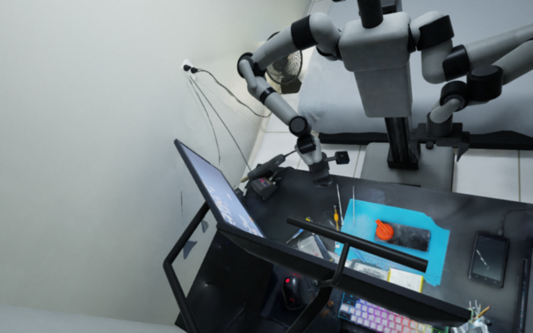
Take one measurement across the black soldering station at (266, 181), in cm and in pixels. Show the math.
True size ~ 10.2 cm
Opposite edges: (258, 174), (275, 189)
Apparent size = sqrt((275 - 258)**2 + (189 - 174)**2) = 23 px
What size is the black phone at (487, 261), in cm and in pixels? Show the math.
True size ~ 14.9 cm
Opposite edges: (484, 283), (493, 234)
Apparent size = sqrt((493 - 484)**2 + (283 - 234)**2) = 50 px
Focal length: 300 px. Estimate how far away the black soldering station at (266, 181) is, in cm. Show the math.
Distance = focal length * true size / apparent size = 300 * 10.2 / 23 = 133.0 cm
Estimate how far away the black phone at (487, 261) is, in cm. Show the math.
Distance = focal length * true size / apparent size = 300 * 14.9 / 50 = 89.4 cm
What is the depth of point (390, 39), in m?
0.828
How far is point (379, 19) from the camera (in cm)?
84.4
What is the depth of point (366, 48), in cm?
87.3
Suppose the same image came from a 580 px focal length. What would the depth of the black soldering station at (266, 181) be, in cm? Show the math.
Distance = focal length * true size / apparent size = 580 * 10.2 / 23 = 257.2 cm
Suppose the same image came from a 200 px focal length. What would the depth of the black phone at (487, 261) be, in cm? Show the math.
Distance = focal length * true size / apparent size = 200 * 14.9 / 50 = 59.6 cm
